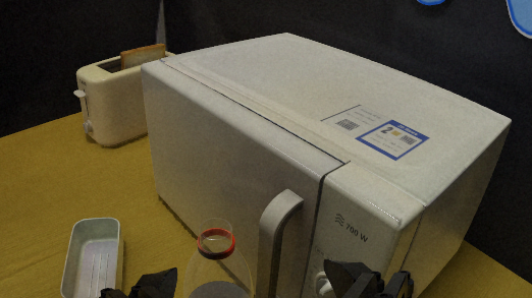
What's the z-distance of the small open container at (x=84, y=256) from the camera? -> The camera is 54.5 centimeters from the small open container.
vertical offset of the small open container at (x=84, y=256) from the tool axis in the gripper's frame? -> The gripper's vertical error to the small open container at (x=84, y=256), expressed in its own frame, is 9.1 centimeters down.
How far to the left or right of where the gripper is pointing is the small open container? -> Close to 23.9 centimeters to the left.
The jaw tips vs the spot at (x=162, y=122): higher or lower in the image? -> The jaw tips are lower in the image.
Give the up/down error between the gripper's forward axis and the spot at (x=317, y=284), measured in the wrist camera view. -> Roughly 5.8 centimeters down.
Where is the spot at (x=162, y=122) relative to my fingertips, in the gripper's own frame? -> The fingertips will meet the spot at (x=162, y=122) after a gripper-frame move of 10.9 centimeters to the left, 11.2 centimeters up and 31.1 centimeters forward.
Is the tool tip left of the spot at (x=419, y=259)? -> Yes
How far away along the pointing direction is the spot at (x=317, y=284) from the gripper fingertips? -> Around 12.2 centimeters forward.
